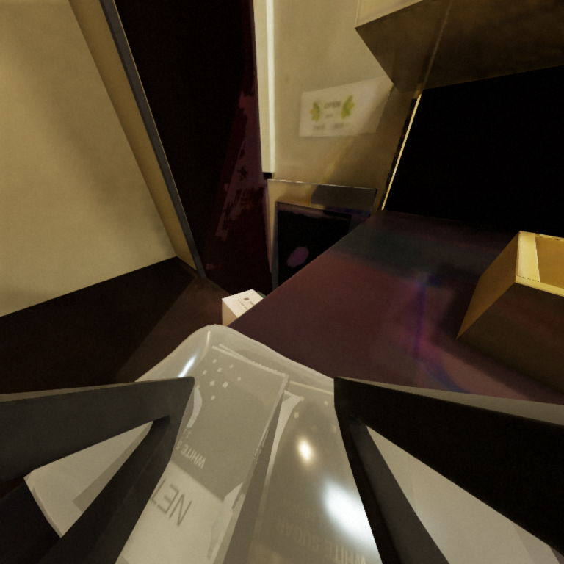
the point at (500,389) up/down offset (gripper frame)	down: 1.4cm
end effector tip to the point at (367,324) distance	10.2cm
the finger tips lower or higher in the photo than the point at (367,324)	lower
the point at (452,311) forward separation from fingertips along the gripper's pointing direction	7.6cm
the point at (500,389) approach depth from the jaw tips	3.0cm
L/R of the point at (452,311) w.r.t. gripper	right
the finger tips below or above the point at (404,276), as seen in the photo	below
